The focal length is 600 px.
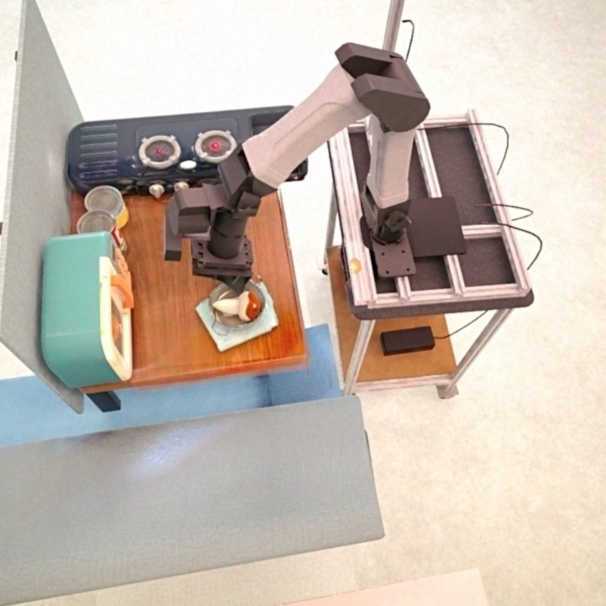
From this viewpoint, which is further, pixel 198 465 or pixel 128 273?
pixel 128 273

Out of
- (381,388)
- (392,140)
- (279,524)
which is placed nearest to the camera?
(279,524)

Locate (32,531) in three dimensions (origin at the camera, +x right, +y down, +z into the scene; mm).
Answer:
(-353, 299, 795)

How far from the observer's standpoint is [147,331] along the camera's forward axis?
41.78 inches

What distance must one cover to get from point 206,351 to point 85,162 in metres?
0.458

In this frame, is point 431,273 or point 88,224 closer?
point 88,224

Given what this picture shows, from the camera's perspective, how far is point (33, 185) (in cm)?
98.7

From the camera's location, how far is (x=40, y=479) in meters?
0.887

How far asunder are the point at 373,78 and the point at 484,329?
0.745 m

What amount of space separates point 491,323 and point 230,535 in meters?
0.778

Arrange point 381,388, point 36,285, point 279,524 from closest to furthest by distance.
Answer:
point 279,524, point 36,285, point 381,388

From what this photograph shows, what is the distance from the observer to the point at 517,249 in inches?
45.57

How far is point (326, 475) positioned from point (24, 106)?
0.764 m

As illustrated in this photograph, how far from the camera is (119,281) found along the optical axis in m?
0.958

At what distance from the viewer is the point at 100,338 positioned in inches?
34.95

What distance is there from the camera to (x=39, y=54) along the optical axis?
111.0cm

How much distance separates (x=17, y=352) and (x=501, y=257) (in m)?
0.888

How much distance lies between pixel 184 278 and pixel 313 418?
362 mm

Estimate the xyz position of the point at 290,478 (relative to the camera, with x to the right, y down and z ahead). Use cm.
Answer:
(-1.7, 24.8, 84.7)

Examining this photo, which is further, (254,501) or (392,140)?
(392,140)

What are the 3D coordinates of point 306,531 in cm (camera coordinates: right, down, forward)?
(0.5, 29.0, 76.0)

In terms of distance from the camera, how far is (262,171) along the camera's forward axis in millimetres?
826

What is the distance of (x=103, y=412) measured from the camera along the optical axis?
3.920 feet
